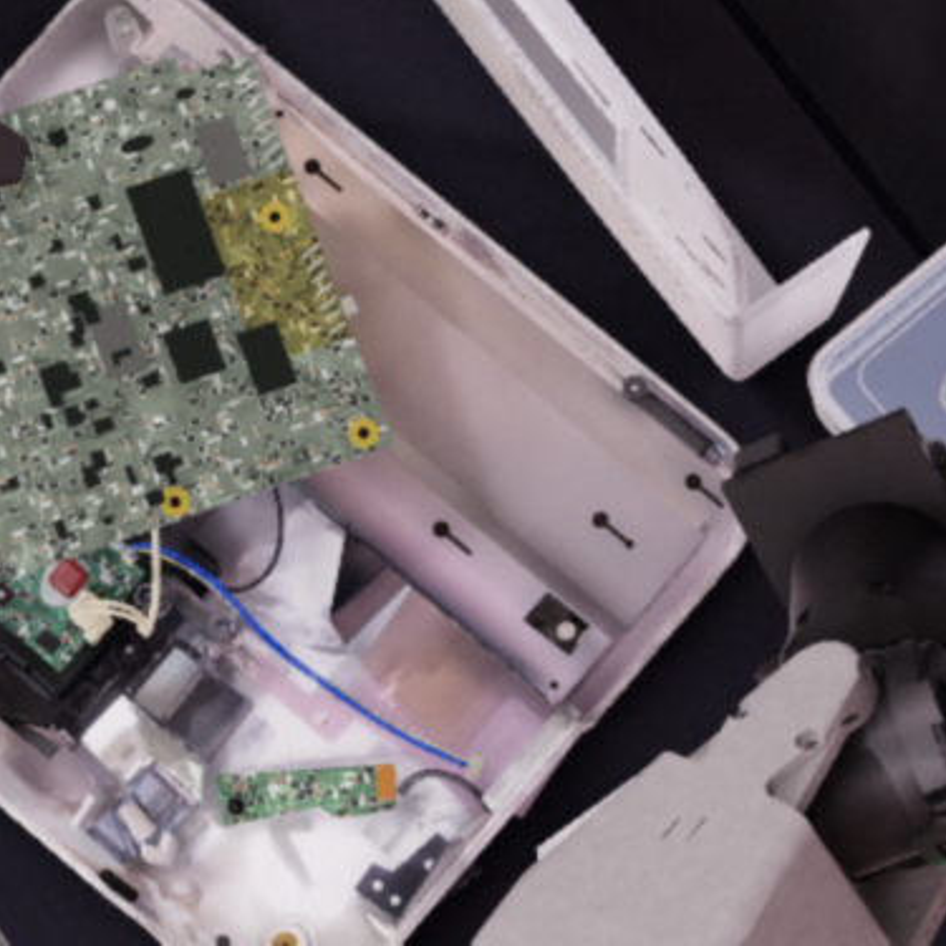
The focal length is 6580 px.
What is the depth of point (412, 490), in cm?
223.0
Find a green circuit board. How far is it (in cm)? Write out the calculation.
Pixel: (99, 283)
Endpoints: (52, 98), (200, 511)
Apparent span = √((200 - 52)² + (511 - 98)²) = 439 px
Actual span ≈ 14.6 cm
Distance from the camera = focal length · actual span / apparent span = 6580 · 14.6 / 439 = 218.8 cm
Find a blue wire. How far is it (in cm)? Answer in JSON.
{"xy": [263, 634], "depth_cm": 226.2}
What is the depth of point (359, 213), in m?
2.28
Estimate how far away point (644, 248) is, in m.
2.22
